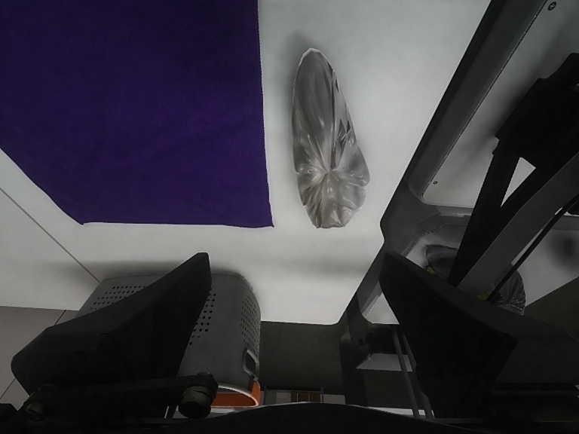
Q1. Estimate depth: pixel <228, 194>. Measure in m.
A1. 0.322 m

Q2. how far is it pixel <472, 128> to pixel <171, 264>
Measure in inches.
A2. 25.5 in

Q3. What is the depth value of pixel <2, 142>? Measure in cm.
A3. 27.5 cm

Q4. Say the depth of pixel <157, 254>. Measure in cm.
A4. 44.0 cm

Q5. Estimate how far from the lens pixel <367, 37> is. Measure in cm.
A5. 19.5 cm

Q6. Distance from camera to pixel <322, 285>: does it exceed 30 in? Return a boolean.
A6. False

